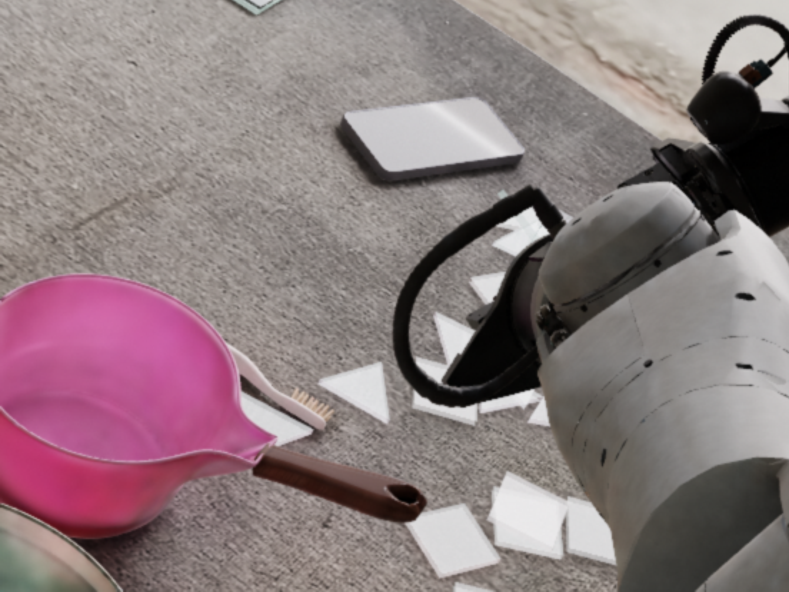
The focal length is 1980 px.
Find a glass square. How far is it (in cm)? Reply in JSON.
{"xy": [541, 515], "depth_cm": 138.5}
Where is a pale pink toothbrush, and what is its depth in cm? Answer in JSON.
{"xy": [313, 419], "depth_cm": 137.6}
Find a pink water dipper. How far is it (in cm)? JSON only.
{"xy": [93, 419], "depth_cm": 131.0}
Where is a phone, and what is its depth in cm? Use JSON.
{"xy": [422, 135], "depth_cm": 167.0}
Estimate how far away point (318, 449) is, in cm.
136.8
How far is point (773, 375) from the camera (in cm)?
67.0
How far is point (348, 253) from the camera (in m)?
1.536
